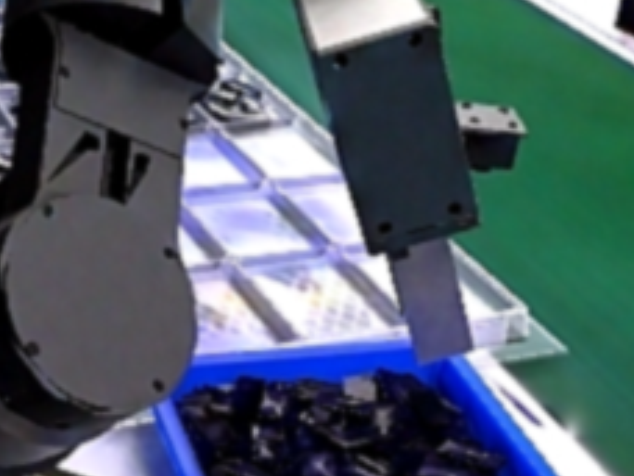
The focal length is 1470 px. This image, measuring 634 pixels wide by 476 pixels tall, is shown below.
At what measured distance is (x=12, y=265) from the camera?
384mm

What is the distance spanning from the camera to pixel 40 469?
0.437 meters

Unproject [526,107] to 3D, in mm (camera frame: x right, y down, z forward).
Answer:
(179, -112, 1259)

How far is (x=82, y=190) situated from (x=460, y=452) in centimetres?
37.4

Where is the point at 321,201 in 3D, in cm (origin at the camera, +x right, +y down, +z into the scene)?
(0.3, -2.4, 99.0)

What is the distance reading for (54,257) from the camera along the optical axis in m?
0.394

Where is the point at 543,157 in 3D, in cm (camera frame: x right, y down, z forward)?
(17.8, -6.4, 116.2)

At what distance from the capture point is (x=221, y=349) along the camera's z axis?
2.635 ft

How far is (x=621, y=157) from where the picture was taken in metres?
1.181

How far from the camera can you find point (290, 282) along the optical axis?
88.2cm

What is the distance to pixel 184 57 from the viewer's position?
43.6 cm

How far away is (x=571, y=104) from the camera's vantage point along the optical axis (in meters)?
1.278

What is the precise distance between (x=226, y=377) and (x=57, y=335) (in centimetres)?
38.7

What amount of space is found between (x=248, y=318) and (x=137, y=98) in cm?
41.7

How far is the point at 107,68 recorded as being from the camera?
425mm
